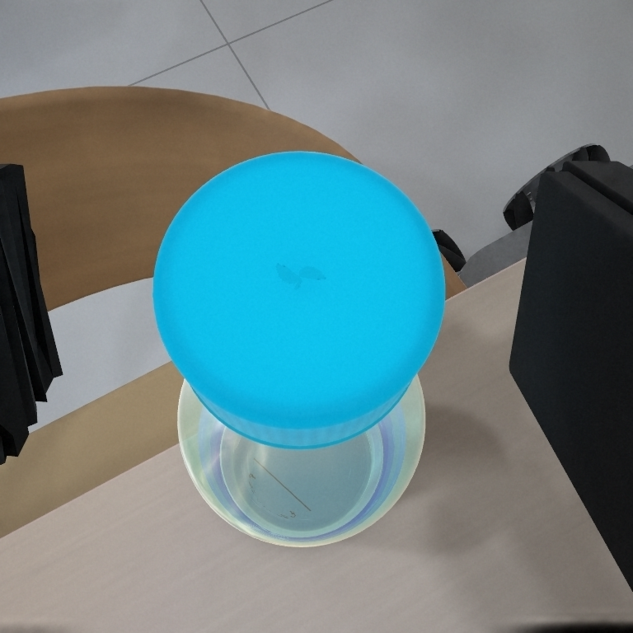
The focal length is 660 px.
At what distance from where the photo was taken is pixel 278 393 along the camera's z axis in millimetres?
61

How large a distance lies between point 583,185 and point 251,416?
0.043 meters

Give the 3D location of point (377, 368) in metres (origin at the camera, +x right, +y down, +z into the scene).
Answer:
(0.006, 0.005, 0.062)

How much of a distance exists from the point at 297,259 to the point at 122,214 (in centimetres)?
38.0

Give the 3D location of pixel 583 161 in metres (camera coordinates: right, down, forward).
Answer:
(0.031, -0.018, 0.076)

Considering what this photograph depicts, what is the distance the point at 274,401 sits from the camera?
6.1cm

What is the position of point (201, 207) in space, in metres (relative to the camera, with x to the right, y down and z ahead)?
(-0.012, -0.011, 0.067)

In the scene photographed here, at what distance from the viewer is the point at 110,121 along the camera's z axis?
14.09 inches

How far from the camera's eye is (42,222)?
0.405 meters

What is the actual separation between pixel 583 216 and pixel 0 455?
2.54 inches

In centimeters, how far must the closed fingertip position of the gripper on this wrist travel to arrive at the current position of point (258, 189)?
1.7

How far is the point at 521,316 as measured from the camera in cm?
8.3

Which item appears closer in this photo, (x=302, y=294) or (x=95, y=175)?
(x=302, y=294)

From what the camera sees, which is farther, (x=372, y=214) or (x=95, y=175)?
(x=95, y=175)

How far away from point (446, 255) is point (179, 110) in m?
0.635

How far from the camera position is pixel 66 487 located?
574 millimetres

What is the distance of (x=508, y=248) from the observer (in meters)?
0.799

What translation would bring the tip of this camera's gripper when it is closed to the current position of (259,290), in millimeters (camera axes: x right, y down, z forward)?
(-2, 2, -17)

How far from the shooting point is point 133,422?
593 millimetres

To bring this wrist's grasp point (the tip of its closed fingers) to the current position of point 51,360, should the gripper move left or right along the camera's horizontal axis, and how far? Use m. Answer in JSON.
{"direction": "left", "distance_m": 0.030}

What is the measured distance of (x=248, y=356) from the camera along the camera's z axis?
62mm

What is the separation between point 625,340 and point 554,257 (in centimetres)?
1.8

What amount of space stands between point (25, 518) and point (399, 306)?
1.933 feet

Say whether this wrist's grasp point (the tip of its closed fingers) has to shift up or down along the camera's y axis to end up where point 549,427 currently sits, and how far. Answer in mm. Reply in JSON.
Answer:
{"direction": "down", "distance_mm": 17}
